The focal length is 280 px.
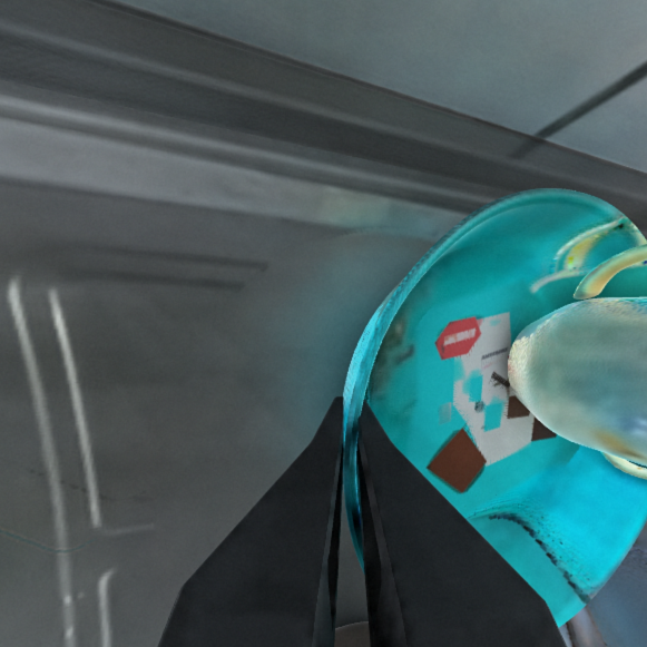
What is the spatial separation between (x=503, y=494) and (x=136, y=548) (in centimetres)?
19.9

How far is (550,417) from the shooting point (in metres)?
0.127

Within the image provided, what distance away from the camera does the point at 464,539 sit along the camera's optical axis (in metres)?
0.042

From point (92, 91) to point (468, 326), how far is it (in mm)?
196

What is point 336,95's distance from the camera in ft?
0.400

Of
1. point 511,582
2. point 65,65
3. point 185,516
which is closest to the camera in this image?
point 511,582

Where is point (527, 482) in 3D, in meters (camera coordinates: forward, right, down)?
(0.165, 0.128, 0.101)

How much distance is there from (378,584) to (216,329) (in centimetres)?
11.7

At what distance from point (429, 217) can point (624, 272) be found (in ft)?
0.334

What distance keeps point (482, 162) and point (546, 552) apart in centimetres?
22.1

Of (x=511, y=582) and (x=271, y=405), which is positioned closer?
(x=511, y=582)

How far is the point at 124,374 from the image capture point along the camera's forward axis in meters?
0.128

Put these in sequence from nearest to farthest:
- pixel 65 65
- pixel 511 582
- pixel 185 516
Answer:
pixel 511 582, pixel 65 65, pixel 185 516

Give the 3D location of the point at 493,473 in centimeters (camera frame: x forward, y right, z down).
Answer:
(15.6, 10.1, 9.0)

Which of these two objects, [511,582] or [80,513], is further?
[80,513]

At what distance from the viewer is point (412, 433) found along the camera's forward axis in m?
0.139

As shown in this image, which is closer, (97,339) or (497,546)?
(97,339)

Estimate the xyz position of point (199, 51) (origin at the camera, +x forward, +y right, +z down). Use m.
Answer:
(0.106, -0.043, -0.094)

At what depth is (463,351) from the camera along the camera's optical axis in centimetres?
14.8

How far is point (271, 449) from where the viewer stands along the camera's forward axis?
14.6 centimetres

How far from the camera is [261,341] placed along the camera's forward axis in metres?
0.146

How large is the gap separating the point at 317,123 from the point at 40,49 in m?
0.099

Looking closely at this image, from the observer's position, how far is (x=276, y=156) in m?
0.146
